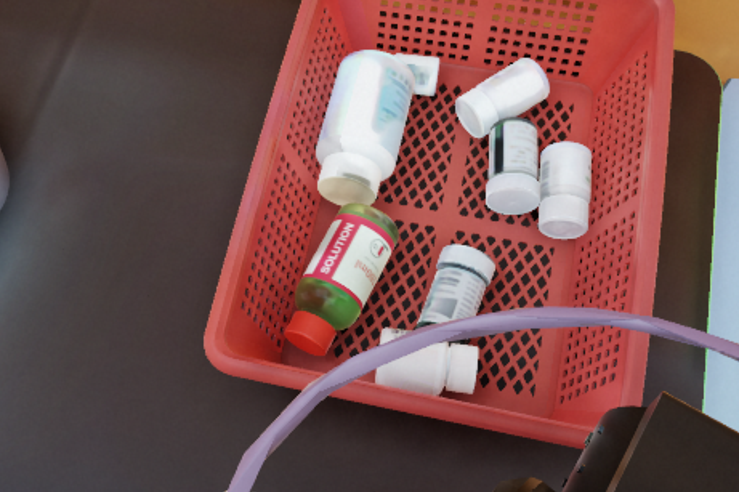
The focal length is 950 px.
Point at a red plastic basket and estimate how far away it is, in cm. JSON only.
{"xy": [608, 53], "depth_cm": 62.2}
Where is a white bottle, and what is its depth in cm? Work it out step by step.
Position in the image: (568, 215)
Opposite edges: (565, 141), (565, 238)
Apparent size = 238 - 141 = 97 px
Real size ~ 6.1 cm
Depth = focal length * real size / apparent size = 950 * 6.1 / 97 = 59.7 cm
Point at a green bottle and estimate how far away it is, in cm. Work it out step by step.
Position in the image: (339, 266)
Opposite edges: (302, 349), (376, 208)
Apparent size = sqrt((376 - 302)**2 + (349 - 208)**2) = 159 px
Real size ~ 9.5 cm
Depth = focal length * real size / apparent size = 950 * 9.5 / 159 = 56.8 cm
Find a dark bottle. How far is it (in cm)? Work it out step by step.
Position in the image: (512, 165)
Opposite edges: (512, 117), (512, 214)
Apparent size = 214 - 117 = 97 px
Real size ~ 6.1 cm
Depth = focal length * real size / apparent size = 950 * 6.1 / 97 = 59.7 cm
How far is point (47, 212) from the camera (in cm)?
63.8
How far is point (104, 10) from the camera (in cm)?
71.0
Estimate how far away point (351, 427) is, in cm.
55.9
